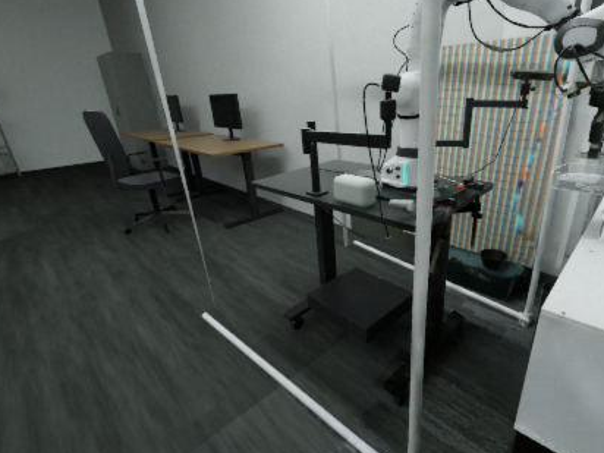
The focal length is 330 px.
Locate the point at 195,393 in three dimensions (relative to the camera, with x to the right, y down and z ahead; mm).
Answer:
(-409, 738, 1549)

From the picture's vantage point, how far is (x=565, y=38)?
0.675 meters

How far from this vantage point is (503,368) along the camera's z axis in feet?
4.456

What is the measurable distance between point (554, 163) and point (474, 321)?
921mm

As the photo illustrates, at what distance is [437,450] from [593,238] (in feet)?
2.981

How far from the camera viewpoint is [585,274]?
57.6 cm

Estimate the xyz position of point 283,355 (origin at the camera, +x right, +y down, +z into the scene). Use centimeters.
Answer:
(-3.3, 64.7, 167.2)

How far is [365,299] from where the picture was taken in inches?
65.95

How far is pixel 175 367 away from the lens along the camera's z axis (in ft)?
5.650

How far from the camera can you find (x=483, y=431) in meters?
1.129

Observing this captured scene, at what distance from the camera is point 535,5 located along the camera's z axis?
30.18 inches

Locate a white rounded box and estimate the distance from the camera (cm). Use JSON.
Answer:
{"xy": [352, 192], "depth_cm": 113.1}

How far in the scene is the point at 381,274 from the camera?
2.235m

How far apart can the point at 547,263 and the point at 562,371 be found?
155.7 centimetres

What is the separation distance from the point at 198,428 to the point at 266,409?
0.259 meters
